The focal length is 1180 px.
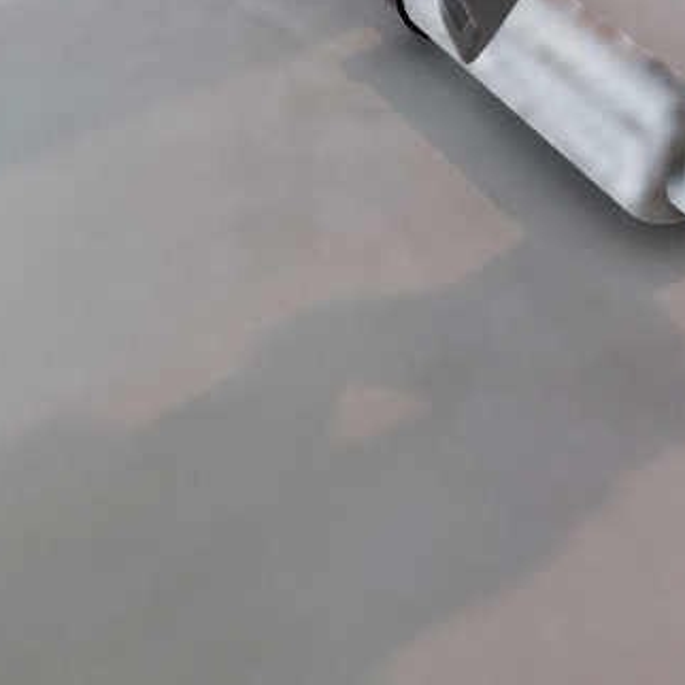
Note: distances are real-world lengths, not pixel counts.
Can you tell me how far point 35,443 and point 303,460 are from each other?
6.4 centimetres

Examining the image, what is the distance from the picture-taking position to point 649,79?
0.270m

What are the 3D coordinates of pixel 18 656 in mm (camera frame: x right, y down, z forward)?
(-61, 58, 235)

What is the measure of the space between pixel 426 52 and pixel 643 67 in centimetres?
10.2

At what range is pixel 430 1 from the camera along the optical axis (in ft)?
1.092

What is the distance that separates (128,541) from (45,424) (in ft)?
0.143

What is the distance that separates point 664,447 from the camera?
23.8 cm

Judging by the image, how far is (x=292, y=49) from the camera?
1.245ft

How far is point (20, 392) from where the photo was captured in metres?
0.287

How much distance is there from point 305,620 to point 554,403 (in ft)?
0.226

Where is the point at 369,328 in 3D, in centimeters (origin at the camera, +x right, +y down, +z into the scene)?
(0.6, -0.4, 27.9)

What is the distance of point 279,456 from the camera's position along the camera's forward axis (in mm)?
257

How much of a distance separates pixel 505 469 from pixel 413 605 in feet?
0.114

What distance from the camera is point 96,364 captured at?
28.9 cm

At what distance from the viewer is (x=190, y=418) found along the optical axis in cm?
27.0

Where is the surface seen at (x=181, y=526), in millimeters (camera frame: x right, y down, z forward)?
(-32, 37, 249)

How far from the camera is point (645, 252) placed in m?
0.279
